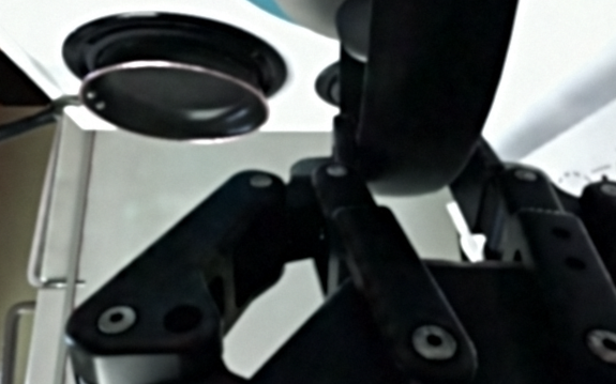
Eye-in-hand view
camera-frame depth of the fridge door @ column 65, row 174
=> 94.3 centimetres
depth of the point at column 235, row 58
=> 52.5 centimetres
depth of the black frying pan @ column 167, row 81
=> 57.0 centimetres
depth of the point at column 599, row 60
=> 47.5 centimetres
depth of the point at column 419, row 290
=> 8.1 centimetres
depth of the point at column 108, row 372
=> 7.8 centimetres
